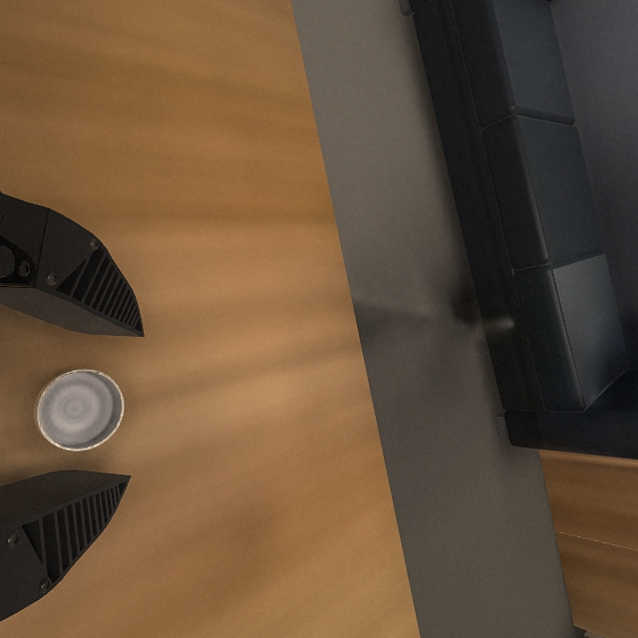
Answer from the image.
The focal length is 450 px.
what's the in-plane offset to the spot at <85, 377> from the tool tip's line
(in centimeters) 1.8 centimeters to the left, 1.0 centimeters up
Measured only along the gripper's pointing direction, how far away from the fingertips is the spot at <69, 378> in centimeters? 0.5 centimeters
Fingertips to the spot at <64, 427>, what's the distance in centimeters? 2.5 centimeters
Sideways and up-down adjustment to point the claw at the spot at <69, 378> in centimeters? 2.2 centimeters to the left, 1.0 centimeters up
